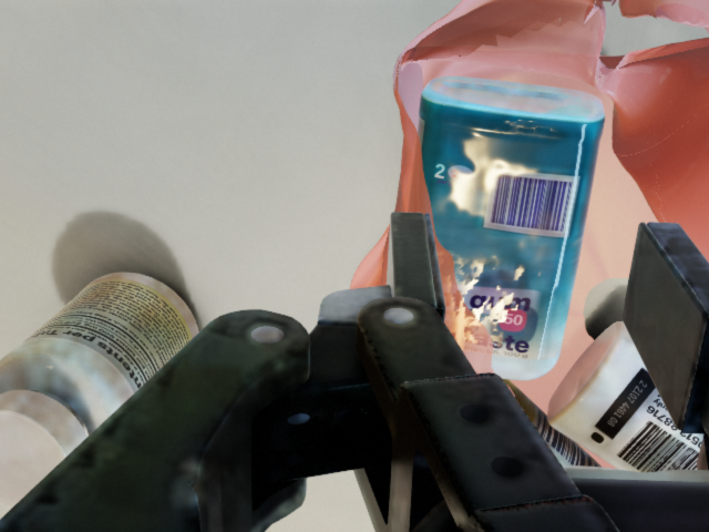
Please report the distance between the lens and the spot at column 186, row 274.
(A) 9.9 inches
(B) 6.9 inches
(C) 14.2 inches
C
Okay, the spot at column 314, row 419 versus the spot at column 101, row 437: which one's closer to the camera?
(A) the spot at column 314, row 419
(B) the spot at column 101, row 437
B
How far from the camera would you say the spot at column 626, row 49 is?
(A) 11.4 inches
(B) 2.4 inches
(C) 5.3 inches
A
